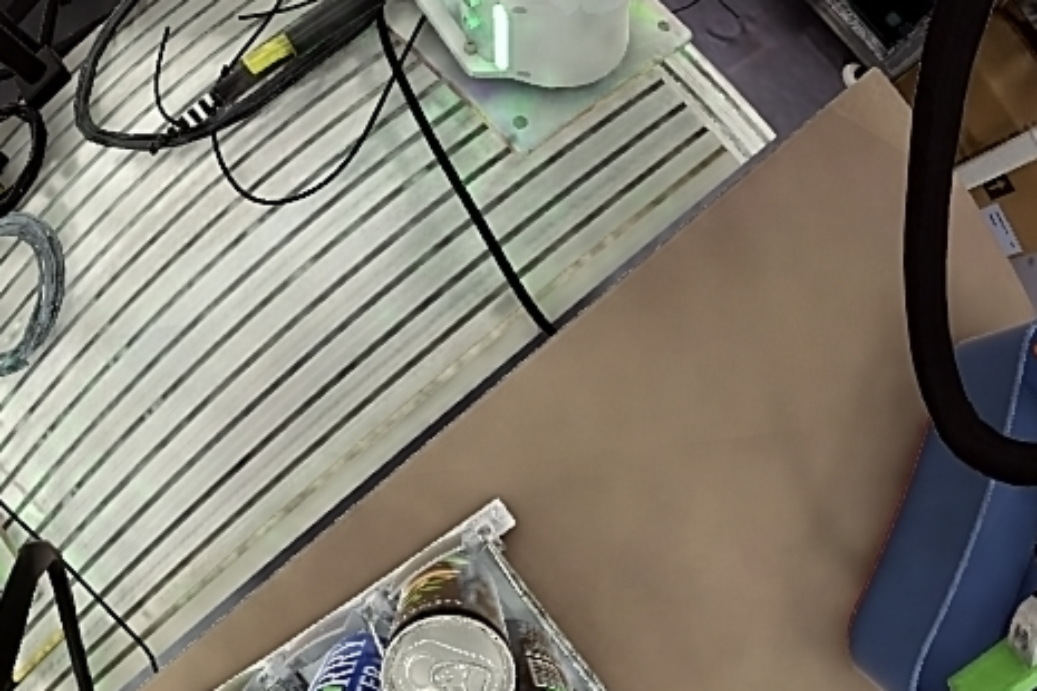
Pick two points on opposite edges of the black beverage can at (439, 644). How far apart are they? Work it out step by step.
True size ≈ 4.6 cm
Endpoints: (385, 644), (510, 644)
Apparent size = 510 - 385 = 125 px
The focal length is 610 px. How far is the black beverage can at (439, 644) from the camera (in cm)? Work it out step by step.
Distance from the camera = focal length * true size / apparent size = 610 * 4.6 / 125 = 22.4 cm
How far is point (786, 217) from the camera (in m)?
0.342
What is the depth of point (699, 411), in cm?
34.5
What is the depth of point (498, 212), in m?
0.479
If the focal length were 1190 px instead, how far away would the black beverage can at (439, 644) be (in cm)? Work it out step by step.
Distance from the camera = focal length * true size / apparent size = 1190 * 4.6 / 125 = 43.8 cm
